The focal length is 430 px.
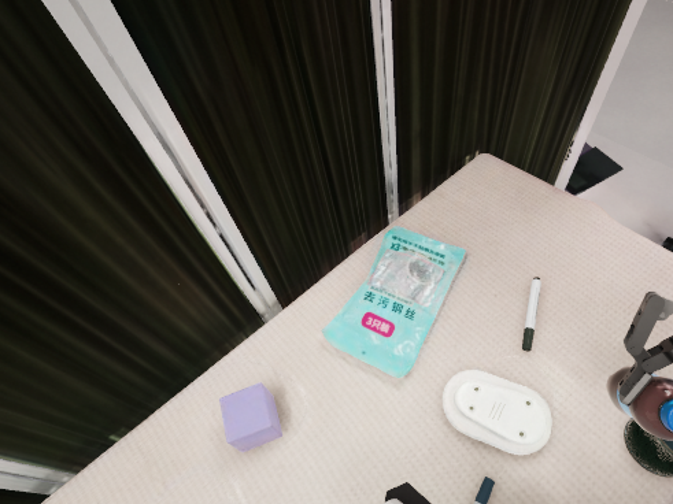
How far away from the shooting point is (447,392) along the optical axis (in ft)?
2.19

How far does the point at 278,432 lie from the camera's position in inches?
26.07

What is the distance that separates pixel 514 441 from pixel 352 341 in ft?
0.94

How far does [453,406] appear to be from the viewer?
654 millimetres

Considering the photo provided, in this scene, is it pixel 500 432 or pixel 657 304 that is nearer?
pixel 657 304

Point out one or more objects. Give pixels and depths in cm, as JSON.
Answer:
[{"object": "purple cube", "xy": [252, 418], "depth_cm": 63.4}, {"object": "white marker", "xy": [536, 292], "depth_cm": 74.2}, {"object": "teal plastic package", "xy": [411, 269], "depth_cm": 78.4}]

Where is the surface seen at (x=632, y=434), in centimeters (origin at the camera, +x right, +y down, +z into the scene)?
(40.6, 25.1, 58.7)

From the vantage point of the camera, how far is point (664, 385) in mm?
390

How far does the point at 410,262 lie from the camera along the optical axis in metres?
0.80

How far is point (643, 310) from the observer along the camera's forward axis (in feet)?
1.28

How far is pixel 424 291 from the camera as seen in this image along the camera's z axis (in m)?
0.76

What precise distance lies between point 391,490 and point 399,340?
1.233ft

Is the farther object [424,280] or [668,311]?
[424,280]

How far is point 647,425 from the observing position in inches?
15.38

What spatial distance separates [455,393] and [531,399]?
108mm

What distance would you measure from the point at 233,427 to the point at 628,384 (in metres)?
0.50

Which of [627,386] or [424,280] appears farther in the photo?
[424,280]

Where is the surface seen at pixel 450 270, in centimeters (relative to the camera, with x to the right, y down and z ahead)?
(21.1, 3.5, 79.0)
